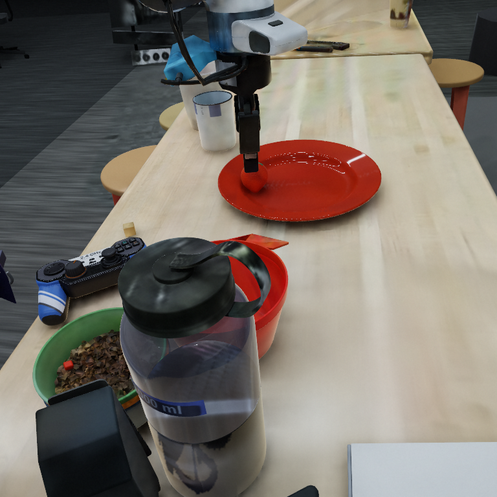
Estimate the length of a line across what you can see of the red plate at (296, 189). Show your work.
Real size ≈ 25.7 cm
Endpoints: (218, 180), (381, 180)
Apparent size = 381 − 218 = 163 px
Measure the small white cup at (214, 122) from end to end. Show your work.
Real size ≈ 11.7 cm
Endpoints: (211, 91), (217, 151)
Apparent size = √((217 − 211)² + (151 − 91)²) = 60 px
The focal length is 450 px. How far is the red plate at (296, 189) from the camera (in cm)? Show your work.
Distance from the camera = focal length × real size / apparent size = 450 × 25.7 / 163 = 71.0 cm
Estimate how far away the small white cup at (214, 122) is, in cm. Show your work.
Distance from the camera = focal length × real size / apparent size = 450 × 11.7 / 60 = 87.8 cm
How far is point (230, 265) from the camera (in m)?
0.27
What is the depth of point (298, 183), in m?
0.74
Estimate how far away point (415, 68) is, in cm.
116.7
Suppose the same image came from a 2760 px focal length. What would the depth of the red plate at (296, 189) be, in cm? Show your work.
Distance from the camera = focal length × real size / apparent size = 2760 × 25.7 / 163 = 435.2 cm
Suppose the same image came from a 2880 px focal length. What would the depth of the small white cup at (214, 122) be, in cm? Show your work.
Distance from the camera = focal length × real size / apparent size = 2880 × 11.7 / 60 = 561.6 cm
